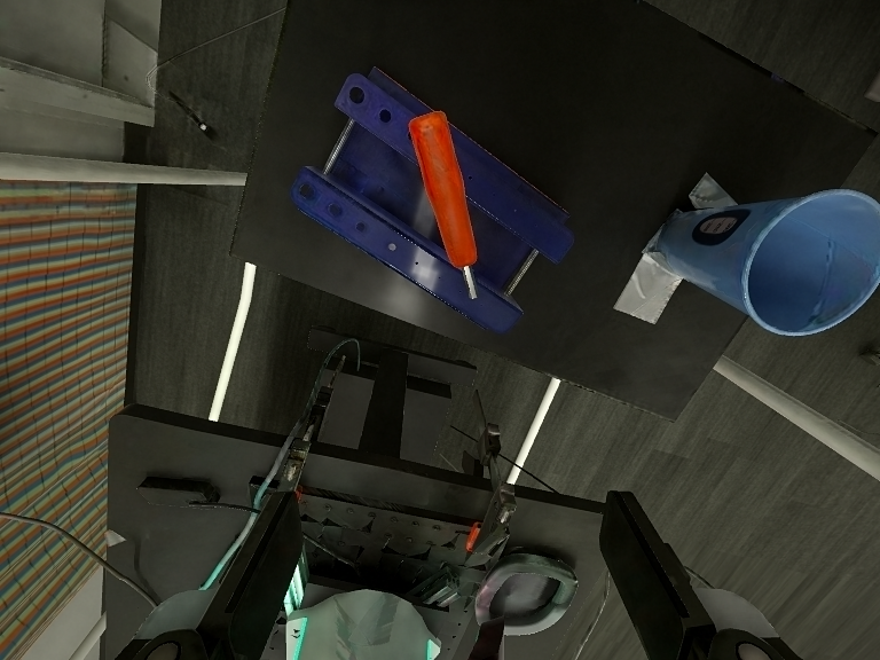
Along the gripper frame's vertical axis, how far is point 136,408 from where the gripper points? The up/down offset of point 136,408 from the tool axis, in the end effector's frame, is 130 mm down.
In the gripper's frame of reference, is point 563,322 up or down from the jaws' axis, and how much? In gripper coordinates, the vertical correction needed to align with point 563,322 is 38 mm down.
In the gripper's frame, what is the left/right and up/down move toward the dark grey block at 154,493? Roughly 309 mm to the left and 217 mm down.
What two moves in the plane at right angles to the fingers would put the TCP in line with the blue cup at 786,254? Slide 265 mm to the right and 41 mm up.
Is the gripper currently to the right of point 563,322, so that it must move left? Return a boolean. false
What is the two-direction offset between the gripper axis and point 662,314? Aligning the claw with point 662,314 in the end effector's frame takes 222 mm to the right and 30 mm down.
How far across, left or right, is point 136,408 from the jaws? 326 mm to the left, approximately.
